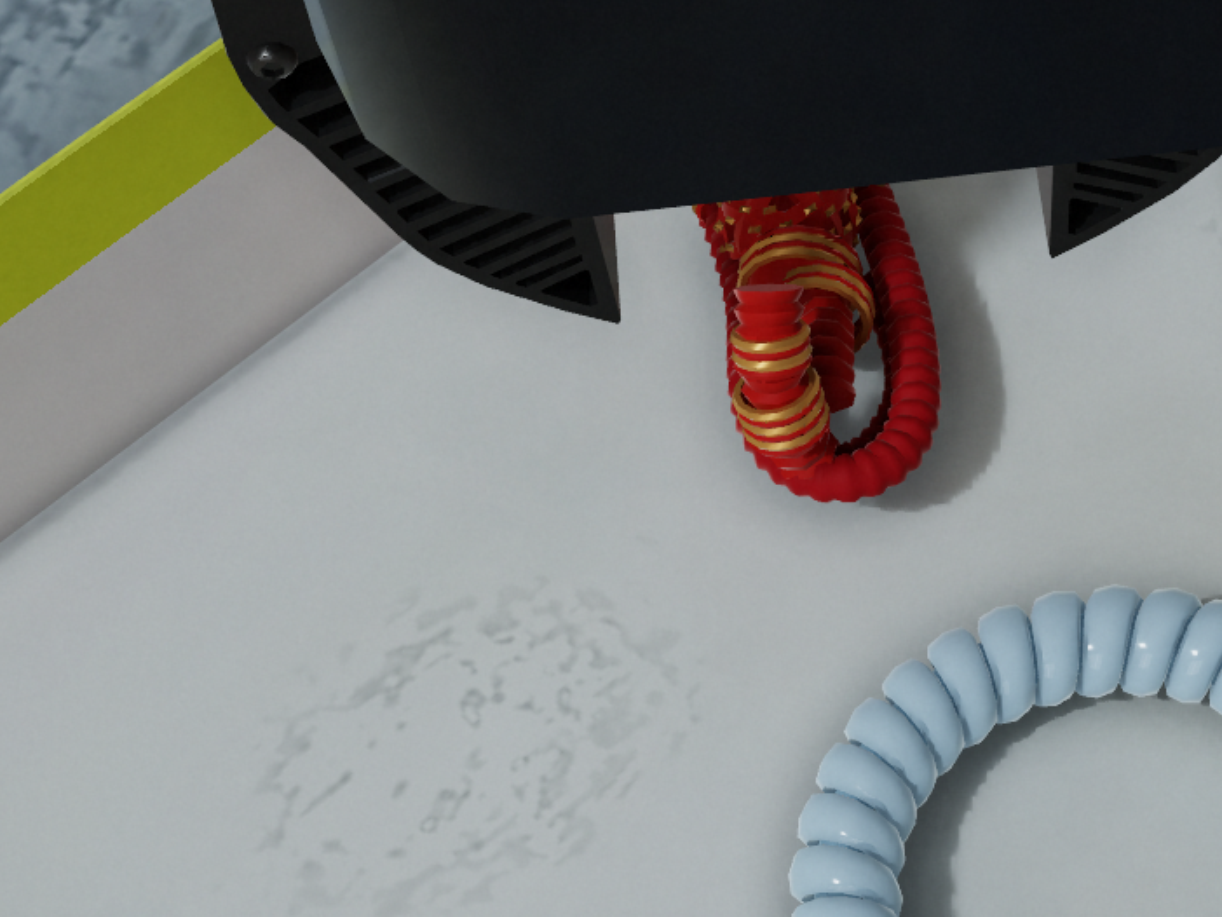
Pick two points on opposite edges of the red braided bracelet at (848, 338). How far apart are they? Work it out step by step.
Real size ≈ 1.9 cm
Edges: (726, 362), (934, 323)
Size in pixels = √((934 − 726)² + (362 − 323)²) = 212 px
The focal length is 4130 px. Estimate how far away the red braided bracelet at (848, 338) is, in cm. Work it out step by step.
Depth = focal length × real size ÷ size in pixels = 4130 × 1.9 ÷ 212 = 37.0 cm
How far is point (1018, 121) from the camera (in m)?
0.149
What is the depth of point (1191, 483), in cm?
37.1
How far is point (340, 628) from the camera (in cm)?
36.8
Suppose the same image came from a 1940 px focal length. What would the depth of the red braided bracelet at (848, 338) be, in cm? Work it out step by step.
Depth = focal length × real size ÷ size in pixels = 1940 × 1.9 ÷ 212 = 17.4 cm
